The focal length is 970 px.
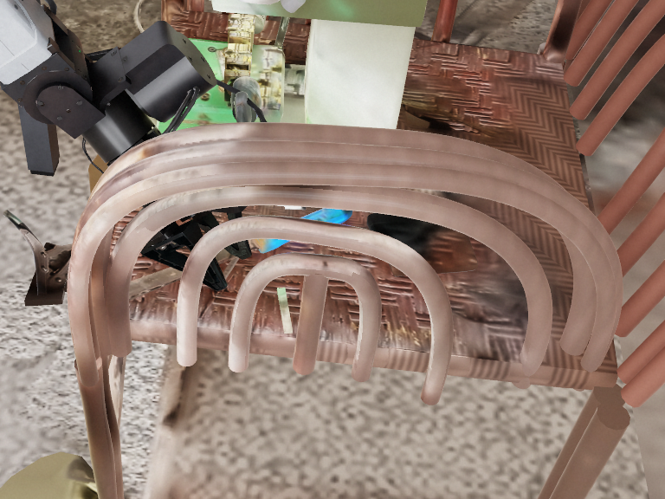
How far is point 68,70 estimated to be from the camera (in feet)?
2.571

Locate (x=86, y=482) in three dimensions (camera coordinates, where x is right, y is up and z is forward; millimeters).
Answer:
(-310, -293, 1219)

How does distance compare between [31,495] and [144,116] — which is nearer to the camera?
[144,116]

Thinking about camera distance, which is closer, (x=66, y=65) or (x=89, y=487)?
(x=66, y=65)

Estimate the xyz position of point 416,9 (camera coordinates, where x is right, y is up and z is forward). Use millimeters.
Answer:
(80, 231, 931)

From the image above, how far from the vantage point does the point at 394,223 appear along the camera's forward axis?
3.358ft

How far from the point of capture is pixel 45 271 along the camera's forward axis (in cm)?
145.7

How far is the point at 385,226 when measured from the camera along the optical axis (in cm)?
102.2

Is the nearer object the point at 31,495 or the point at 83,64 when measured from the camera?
the point at 83,64

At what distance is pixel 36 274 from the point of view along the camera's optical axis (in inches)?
57.05

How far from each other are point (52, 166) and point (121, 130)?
2.617 ft

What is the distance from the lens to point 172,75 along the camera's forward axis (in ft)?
2.724

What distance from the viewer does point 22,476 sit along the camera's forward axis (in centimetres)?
122.4

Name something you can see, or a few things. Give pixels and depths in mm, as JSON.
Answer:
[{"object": "thin flat strip", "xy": [284, 304], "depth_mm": 954}]

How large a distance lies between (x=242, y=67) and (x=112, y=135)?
0.193 m

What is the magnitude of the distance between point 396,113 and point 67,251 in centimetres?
67.2

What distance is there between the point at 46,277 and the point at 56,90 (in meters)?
0.714

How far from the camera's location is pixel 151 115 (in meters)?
0.847
